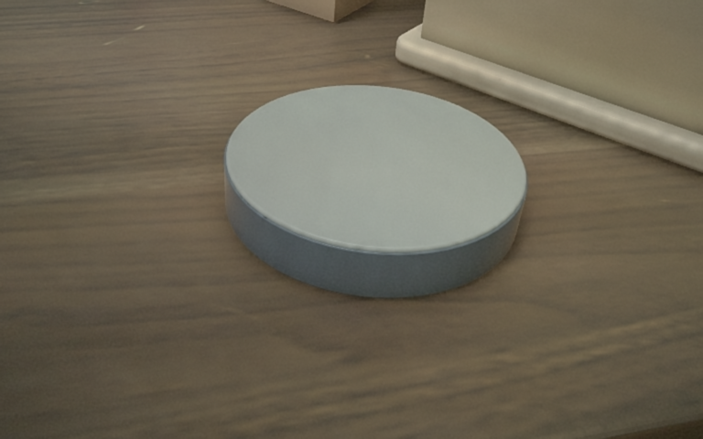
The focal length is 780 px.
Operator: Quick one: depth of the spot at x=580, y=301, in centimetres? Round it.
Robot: Roughly 20 cm from the viewpoint.
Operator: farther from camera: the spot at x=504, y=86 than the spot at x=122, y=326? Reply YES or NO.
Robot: YES
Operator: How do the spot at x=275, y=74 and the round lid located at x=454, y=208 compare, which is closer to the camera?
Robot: Looks like the round lid located at x=454, y=208.
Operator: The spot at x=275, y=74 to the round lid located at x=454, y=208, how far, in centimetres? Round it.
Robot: Just about 12 cm.
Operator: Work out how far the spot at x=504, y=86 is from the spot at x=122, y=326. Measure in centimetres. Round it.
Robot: Straight line: 17 cm.
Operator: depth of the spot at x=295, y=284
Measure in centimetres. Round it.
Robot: 20 cm or so.
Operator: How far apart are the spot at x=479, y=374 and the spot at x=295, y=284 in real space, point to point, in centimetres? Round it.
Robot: 5 cm
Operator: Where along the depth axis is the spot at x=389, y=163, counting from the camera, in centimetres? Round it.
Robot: Its depth is about 22 cm.
